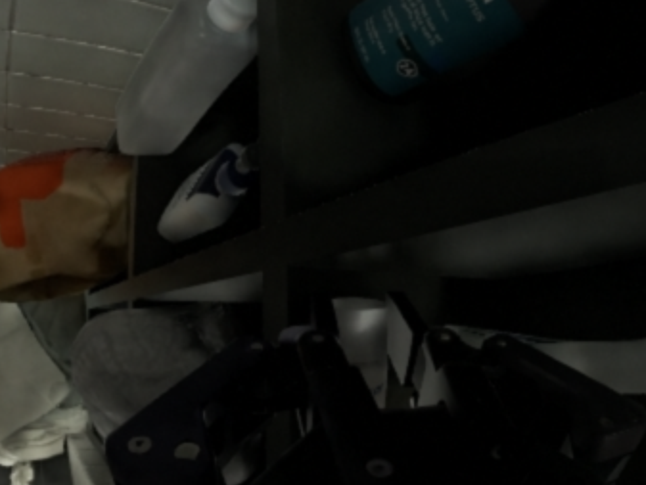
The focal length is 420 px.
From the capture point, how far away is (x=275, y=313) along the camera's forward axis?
17.8 cm

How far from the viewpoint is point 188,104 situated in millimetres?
310

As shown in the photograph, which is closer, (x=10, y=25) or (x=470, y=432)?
(x=470, y=432)

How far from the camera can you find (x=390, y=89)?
0.220 meters

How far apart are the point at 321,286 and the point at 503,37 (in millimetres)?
145

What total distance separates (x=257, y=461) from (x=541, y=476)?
11.39 inches

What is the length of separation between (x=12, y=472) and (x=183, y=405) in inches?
27.90

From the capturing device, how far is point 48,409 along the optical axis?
1.765ft

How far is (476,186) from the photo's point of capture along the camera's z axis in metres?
0.111

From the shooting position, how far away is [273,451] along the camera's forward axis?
6.65 inches

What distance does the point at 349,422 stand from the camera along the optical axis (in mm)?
79

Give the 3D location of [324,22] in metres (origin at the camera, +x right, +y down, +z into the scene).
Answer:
(0.004, -0.128, 0.224)

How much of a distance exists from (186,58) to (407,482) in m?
0.262

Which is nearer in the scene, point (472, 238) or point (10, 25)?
point (472, 238)

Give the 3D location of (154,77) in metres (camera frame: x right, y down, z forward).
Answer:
(-0.121, -0.123, 0.277)

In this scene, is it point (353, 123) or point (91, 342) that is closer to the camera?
point (353, 123)

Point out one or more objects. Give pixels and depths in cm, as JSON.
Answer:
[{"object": "small white bottle", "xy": [194, 211], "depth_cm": 30.6}, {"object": "white rag", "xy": [48, 434], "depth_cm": 52.7}, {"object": "tall white bottle", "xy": [183, 45], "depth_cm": 23.7}, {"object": "body wash bottle", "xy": [392, 35], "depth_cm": 19.7}, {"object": "brown bag", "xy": [66, 204], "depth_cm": 39.0}]

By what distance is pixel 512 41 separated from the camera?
0.570ft
